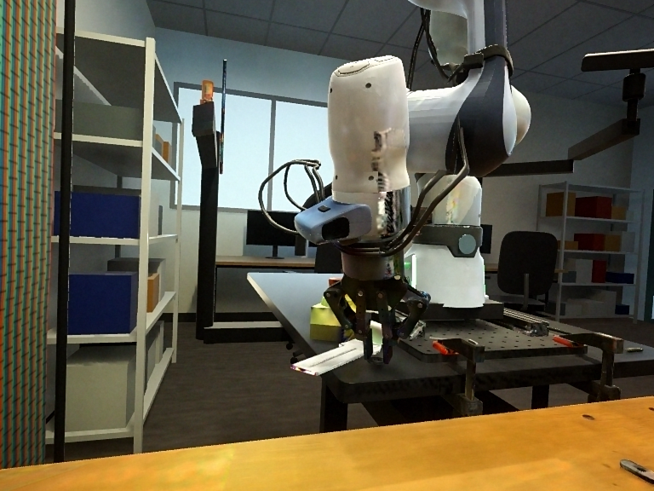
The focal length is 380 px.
**How far does the slot nut at x=629, y=467 lie from the point of view of this shot? Tell me briefly.**
Maybe 25.2 cm.

**Taking 29 cm as the threshold, is the white bracket at x=332, y=355 beyond it from the camera?**
yes

**The point at x=61, y=260 or the point at x=106, y=287: which one is farther away from the camera? Tell me briefly.**
Probably the point at x=106, y=287.

**Please tell me whether the point at x=628, y=52 or the point at x=390, y=90 is farther from the camera. Answer in a sentence.**
My answer is the point at x=628, y=52.

